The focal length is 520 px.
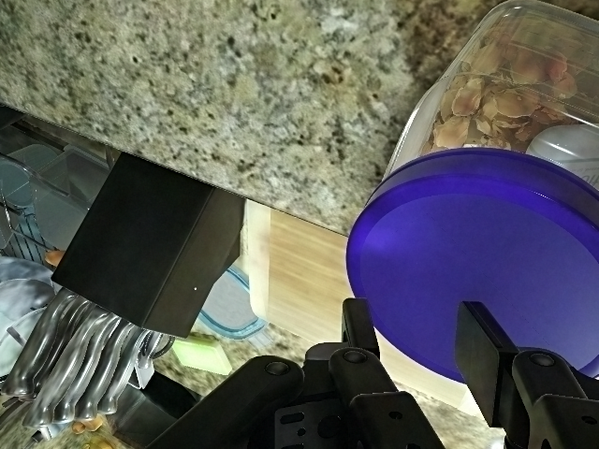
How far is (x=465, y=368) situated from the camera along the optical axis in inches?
6.22

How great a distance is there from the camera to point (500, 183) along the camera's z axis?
0.18 meters

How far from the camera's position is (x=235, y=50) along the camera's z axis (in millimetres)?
408

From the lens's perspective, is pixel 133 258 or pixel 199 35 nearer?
pixel 199 35

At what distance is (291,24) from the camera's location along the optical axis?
1.225ft

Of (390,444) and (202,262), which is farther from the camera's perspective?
(202,262)

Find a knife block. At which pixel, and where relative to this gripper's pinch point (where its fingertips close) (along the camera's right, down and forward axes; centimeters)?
(151, 210), offset (-19.5, -4.8, 39.3)

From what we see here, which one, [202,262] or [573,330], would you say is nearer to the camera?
[573,330]

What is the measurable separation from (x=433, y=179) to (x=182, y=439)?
128 millimetres

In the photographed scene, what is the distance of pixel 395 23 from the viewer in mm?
338

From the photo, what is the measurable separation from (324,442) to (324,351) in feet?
0.08

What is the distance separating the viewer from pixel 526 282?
0.634 feet

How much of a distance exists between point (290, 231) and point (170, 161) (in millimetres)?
174

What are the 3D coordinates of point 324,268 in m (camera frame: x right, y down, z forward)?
(0.030, 0.054, 0.638)

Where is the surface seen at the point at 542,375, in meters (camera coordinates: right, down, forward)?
(0.054, 0.033, 0.116)

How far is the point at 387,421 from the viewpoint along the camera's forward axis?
9.3cm

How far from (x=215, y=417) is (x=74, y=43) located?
48.1 centimetres

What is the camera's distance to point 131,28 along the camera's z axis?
44.6 centimetres
